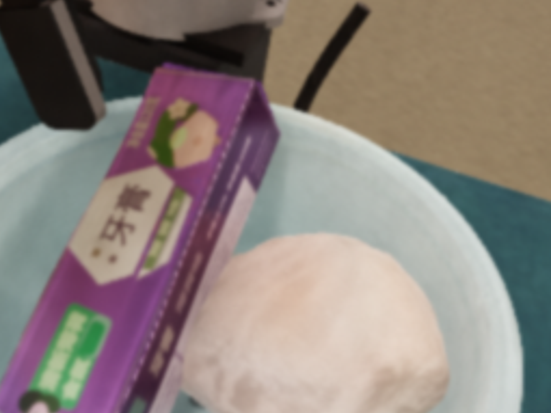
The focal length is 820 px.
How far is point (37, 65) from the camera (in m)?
0.228
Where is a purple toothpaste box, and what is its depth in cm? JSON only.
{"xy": [154, 243], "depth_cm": 34.2}
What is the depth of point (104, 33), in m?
0.612
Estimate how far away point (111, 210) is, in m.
0.358
